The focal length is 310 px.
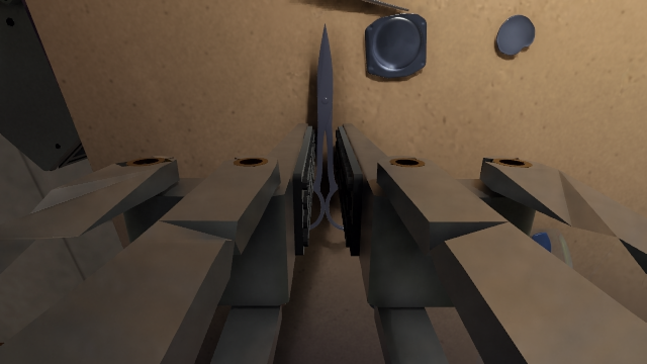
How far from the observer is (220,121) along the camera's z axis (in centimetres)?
14.2

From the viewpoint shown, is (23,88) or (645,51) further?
(23,88)

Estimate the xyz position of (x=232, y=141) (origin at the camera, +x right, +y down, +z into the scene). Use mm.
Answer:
(-43, -19, 145)

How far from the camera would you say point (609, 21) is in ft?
0.421

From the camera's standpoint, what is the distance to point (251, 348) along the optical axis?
0.161ft

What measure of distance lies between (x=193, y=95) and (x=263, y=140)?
0.120 feet

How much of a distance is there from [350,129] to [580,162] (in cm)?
11.9

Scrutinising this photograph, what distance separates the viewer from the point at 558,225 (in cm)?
15.9

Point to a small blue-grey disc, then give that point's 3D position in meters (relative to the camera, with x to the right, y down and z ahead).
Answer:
[521, 29], at (0.083, -0.064, 0.128)

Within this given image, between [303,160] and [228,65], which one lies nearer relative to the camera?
[303,160]

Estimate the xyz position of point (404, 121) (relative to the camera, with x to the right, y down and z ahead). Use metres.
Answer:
(0.038, -0.028, 0.142)

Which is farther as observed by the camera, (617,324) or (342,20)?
(342,20)

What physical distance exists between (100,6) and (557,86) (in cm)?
20.0

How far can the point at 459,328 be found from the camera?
0.181m

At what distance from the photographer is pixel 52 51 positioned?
132mm

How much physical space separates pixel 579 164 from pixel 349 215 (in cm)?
14.2

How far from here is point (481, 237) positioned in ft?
0.092

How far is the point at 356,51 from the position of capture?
0.132 metres
